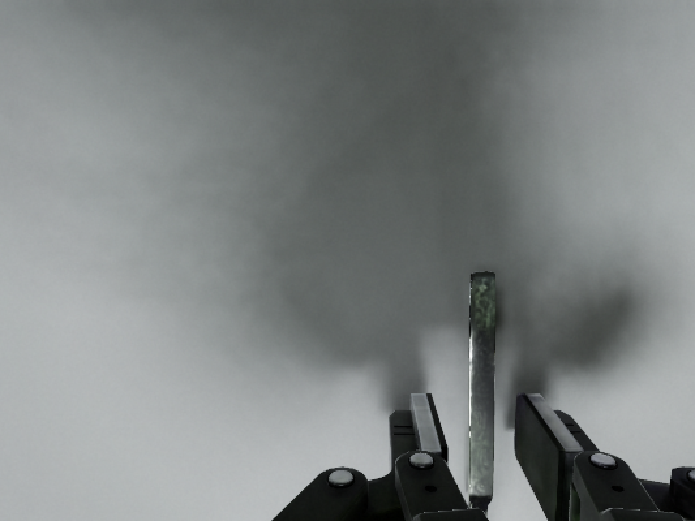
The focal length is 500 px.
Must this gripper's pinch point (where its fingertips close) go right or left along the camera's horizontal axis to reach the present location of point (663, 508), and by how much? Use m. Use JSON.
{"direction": "right", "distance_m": 0.027}

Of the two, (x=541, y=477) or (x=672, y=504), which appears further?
(x=541, y=477)

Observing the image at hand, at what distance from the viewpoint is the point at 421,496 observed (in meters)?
0.10

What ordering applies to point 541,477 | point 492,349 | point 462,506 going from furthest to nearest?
point 492,349
point 541,477
point 462,506

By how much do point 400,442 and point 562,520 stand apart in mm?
43

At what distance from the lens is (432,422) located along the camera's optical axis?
0.442 ft

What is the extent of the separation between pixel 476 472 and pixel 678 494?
0.07m

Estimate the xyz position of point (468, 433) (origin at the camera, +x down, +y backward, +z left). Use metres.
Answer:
(0.057, -0.163, -0.040)

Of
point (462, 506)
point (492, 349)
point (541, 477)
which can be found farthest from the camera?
point (492, 349)

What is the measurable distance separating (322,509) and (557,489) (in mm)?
61

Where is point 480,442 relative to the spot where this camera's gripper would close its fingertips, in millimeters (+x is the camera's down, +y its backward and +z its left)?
(8, -6, -4)

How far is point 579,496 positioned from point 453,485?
29mm

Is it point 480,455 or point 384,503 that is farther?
point 480,455

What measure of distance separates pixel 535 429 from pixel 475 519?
0.06 metres

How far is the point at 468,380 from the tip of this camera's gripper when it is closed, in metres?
0.01

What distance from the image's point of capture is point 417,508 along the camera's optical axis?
9.6 centimetres

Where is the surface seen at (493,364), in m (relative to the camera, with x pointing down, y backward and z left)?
(0.034, -0.160, -0.048)

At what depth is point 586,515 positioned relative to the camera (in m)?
0.10

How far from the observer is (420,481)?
10.5 cm

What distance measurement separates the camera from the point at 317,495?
0.10 metres

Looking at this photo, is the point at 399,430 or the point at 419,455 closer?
the point at 419,455

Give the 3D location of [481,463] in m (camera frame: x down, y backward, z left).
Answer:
(0.067, -0.163, -0.045)

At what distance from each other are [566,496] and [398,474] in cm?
4.5

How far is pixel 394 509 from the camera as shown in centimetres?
10.5

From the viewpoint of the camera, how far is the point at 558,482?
11.9cm

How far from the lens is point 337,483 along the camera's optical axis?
0.10 meters
